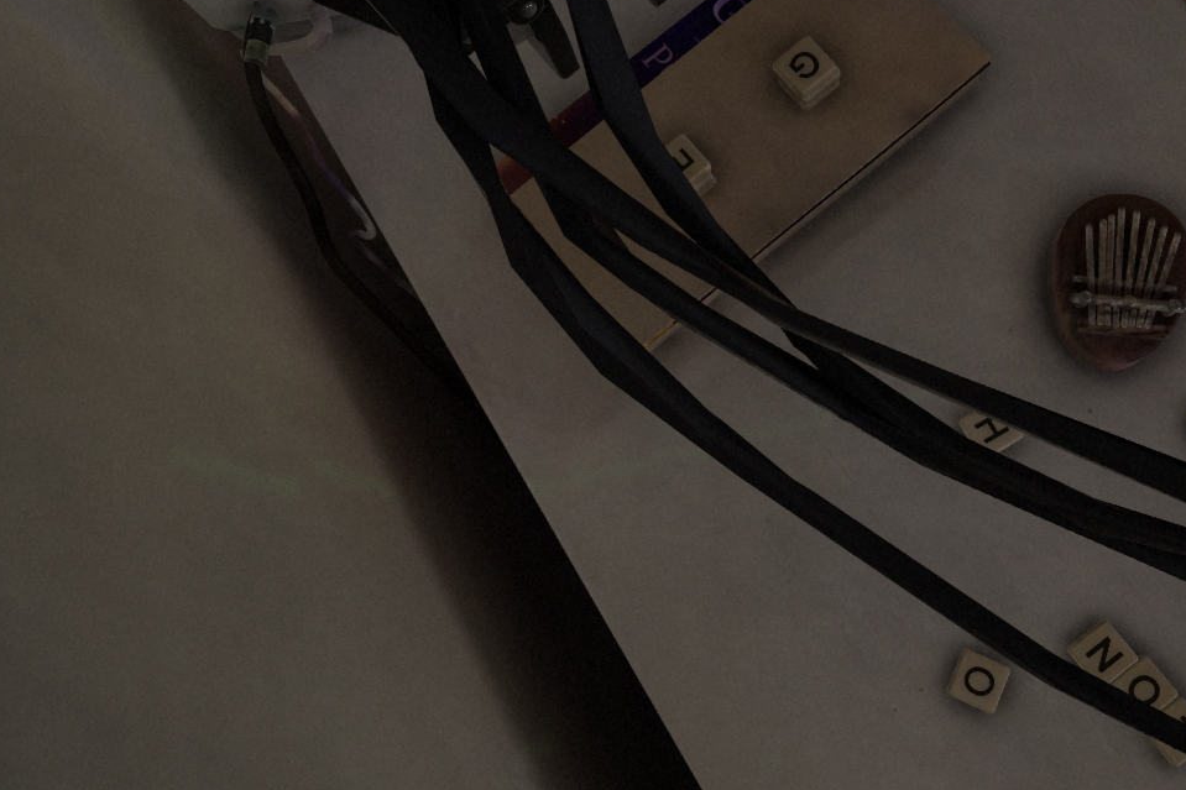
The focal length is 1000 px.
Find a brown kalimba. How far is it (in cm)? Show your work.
Location: (1100, 255)
Edges: (1119, 194), (1119, 369)
Apparent size = 369 - 194 = 175 px
Actual size ~ 7.2 cm
Depth = focal length * actual size / apparent size = 1000 * 7.2 / 175 = 41.1 cm
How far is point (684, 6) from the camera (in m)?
0.467
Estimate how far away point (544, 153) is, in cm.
12.2
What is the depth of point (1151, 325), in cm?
39.2
